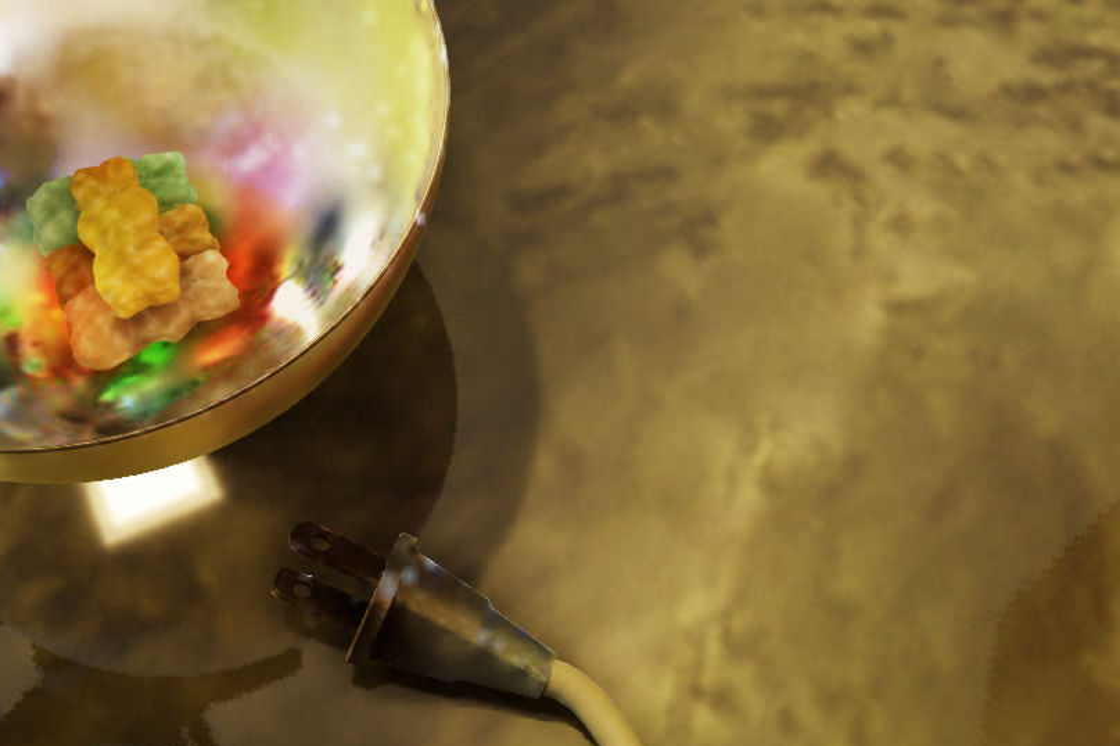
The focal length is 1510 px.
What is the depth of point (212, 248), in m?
0.283
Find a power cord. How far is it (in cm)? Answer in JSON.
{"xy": [417, 595], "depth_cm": 23.7}
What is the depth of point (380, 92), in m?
0.274
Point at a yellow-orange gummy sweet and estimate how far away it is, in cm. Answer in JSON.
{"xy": [124, 229], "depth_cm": 27.2}
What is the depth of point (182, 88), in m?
0.299
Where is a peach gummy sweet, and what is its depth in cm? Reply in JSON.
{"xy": [89, 339], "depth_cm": 26.9}
